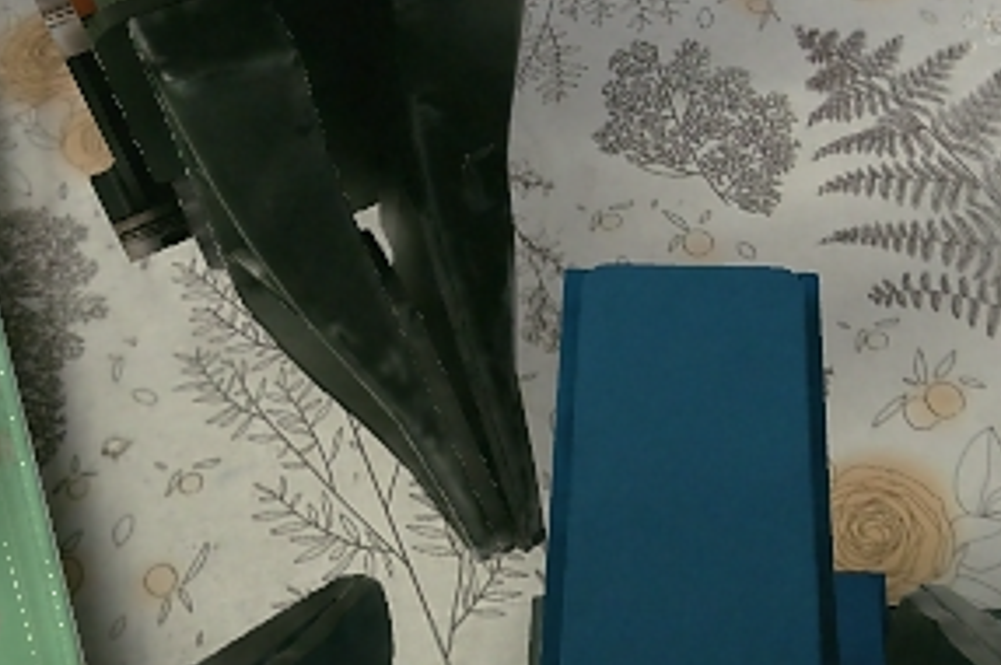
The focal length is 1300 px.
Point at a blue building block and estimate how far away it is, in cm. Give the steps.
Location: (708, 663)
Endpoints: (546, 540), (832, 548)
Size in pixels = √((832 − 546)² + (548 − 540)²) = 286 px
Actual size ≈ 3.2 cm
Depth = focal length × actual size ÷ size in pixels = 1300 × 3.2 ÷ 286 = 14.5 cm
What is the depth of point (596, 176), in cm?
37.8
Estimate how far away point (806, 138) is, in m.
0.385
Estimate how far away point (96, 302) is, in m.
0.358
